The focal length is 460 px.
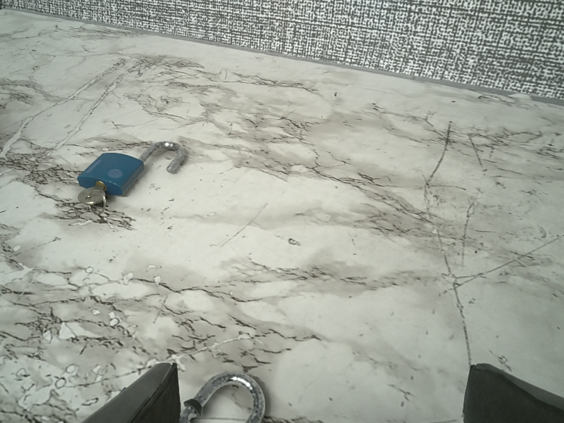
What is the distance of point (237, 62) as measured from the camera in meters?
0.533

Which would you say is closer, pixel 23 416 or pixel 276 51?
pixel 23 416

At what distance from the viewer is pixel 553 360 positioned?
235 millimetres

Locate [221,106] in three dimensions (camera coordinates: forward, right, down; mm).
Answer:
(449, -60, -104)

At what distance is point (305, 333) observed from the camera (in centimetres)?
24.7

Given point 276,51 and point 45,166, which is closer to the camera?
point 45,166

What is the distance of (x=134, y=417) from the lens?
0.214 ft

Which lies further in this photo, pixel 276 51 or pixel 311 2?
pixel 276 51

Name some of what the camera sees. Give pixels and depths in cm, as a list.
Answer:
- silver key (98, 196): 32.4 cm
- blue padlock (111, 168): 33.9 cm

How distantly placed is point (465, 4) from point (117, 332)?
455 mm

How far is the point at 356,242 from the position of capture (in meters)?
0.300

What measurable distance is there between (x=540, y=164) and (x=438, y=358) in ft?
0.695

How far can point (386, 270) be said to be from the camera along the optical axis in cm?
28.1

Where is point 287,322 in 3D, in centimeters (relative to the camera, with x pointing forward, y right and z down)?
(25.2, 0.3, 6.1)

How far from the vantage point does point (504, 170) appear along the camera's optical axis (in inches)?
14.21

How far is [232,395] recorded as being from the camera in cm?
21.9

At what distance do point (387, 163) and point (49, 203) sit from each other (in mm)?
263

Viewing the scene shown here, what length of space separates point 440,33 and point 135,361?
45.0 cm
